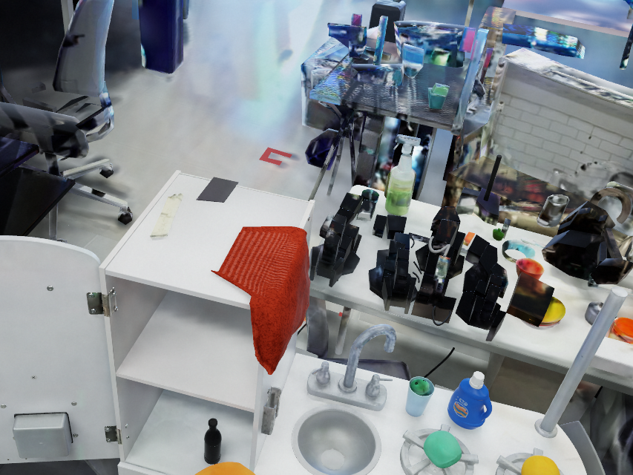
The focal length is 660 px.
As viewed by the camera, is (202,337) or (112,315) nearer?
(112,315)

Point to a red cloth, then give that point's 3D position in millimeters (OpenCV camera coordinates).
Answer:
(265, 254), at (-78, 25, 1004)

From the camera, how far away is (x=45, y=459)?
1201 mm

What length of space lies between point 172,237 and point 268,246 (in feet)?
0.491

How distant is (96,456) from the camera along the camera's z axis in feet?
3.985

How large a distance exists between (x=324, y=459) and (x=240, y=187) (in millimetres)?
532

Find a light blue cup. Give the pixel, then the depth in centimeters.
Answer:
[415, 404], 124.7 centimeters

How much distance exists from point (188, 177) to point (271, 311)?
1.202 feet

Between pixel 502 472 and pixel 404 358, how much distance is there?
55.62 inches

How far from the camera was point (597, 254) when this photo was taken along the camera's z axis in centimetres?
204.8

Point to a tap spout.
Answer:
(358, 341)

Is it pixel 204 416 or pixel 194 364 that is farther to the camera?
pixel 204 416

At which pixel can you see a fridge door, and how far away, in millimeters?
(14, 355), 1034 millimeters

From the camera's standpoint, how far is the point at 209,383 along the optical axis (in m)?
1.082

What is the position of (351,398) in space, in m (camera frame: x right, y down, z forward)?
(0.067, 0.309, 1.272)

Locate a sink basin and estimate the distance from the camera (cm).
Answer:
(343, 448), 125.7 cm

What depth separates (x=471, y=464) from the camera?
118.3 cm

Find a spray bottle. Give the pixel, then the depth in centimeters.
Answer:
(393, 194), 224.9 centimeters

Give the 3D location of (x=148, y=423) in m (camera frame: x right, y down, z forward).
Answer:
(-0.330, 0.366, 1.293)

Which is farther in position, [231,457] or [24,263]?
[231,457]

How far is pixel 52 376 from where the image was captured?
1074 millimetres

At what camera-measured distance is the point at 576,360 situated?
116.5cm

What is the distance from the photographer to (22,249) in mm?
915
